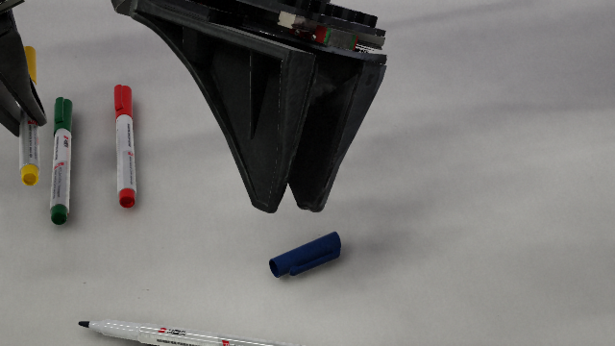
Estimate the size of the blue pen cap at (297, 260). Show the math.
True span ~ 4.1 cm
Edge pixels: (271, 272), (341, 242)
Span in the image = sqrt((341 - 271)**2 + (272 - 242)**2) = 76 px
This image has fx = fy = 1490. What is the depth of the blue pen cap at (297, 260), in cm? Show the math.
Distance = focal length * true span / span in the image = 1490 * 4.1 / 76 = 80.4 cm
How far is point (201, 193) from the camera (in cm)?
87.8
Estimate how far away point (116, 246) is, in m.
0.835
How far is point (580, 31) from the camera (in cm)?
102.8
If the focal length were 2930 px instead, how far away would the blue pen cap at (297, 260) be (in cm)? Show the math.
Distance = focal length * true span / span in the image = 2930 * 4.1 / 76 = 158.1 cm
